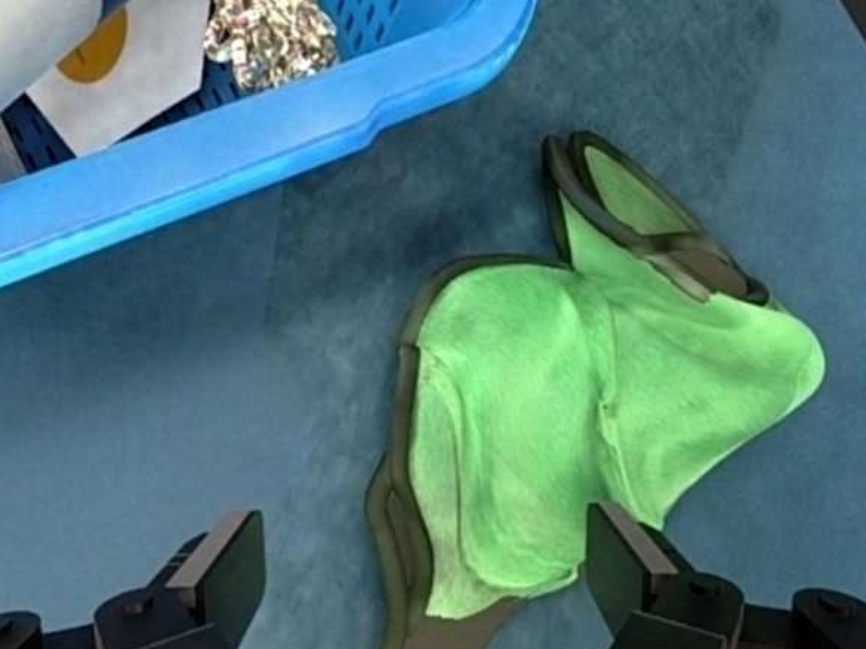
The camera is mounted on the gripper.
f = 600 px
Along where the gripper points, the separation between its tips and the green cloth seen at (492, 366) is 3.4 inches.
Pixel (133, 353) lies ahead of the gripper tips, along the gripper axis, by 4.2 inches.
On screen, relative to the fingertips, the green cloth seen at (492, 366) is higher.
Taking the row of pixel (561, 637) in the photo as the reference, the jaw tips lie above it.
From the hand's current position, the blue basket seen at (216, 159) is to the left.
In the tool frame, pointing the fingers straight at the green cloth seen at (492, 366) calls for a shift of 1.0 inches right and 1.1 inches up.
